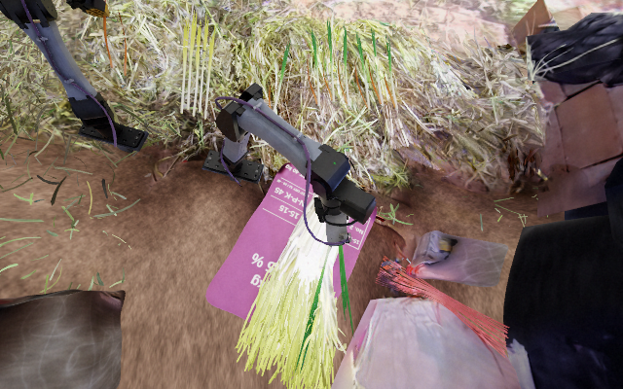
Prompt: Measure how far the translucent plastic bag at column 441, row 265 and the yellow-green white stalks at column 291, row 304 are from each other. Answer in centimetres.
Response: about 59.5 cm

Prompt: Measure how far the plant stalk at column 192, row 43 and the orange red tying strings at column 392, row 267 are from each other. Answer in centimetres.
Response: about 127.5 cm

Prompt: Measure how far the purple sack at column 236, row 294 and point column 26, row 22 are from each other. Answer in centimetres.
Response: about 89.8 cm

Prompt: Measure how far point column 332, row 121 and point column 383, row 163 are from each other. Answer in centimetres.
Response: about 29.9 cm

Prompt: Measure how far point column 19, row 373 and point column 414, row 88 are from each other. Answer in centimetres.
Response: about 157.4 cm

Prompt: Measure how far point column 348, row 176 and point column 67, row 374 are from each other. Answer in centimetres.
Response: about 105.3 cm

